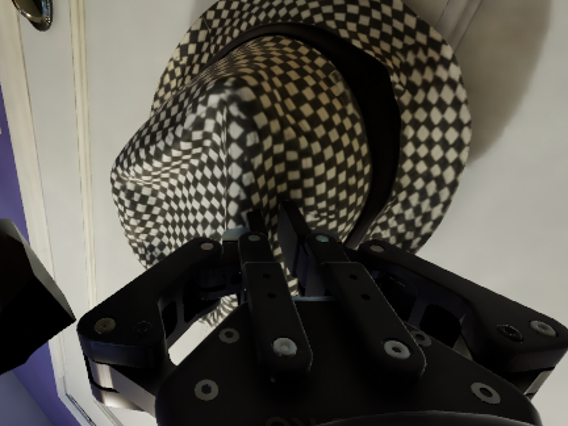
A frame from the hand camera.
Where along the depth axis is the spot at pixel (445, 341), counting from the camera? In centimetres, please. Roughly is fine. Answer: Roughly 12 cm
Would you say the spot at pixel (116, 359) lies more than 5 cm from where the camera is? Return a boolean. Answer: True
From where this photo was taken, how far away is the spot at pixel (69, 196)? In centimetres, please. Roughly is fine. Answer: Roughly 49 cm
